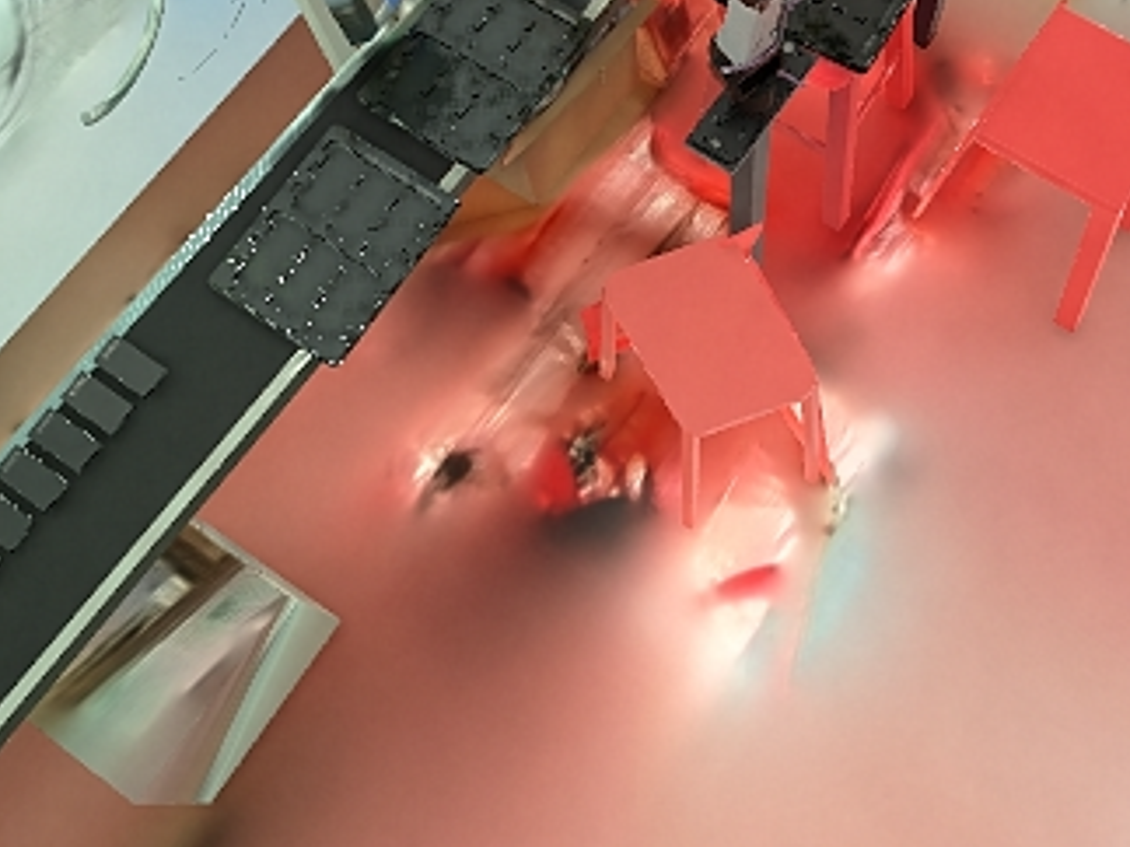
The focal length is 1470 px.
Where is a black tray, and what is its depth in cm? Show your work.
Location: (299, 281)
Edge pixels: (269, 328), (396, 161)
Span in pixels = √((396 − 269)² + (328 − 161)²) = 210 px
True span ≈ 27.6 cm
Depth = focal length × true span ÷ span in pixels = 1470 × 27.6 ÷ 210 = 193.2 cm
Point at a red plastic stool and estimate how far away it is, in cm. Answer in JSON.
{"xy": [841, 141], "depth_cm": 247.0}
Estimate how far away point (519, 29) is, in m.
2.056
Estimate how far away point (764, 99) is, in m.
1.937
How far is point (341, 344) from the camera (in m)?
1.889
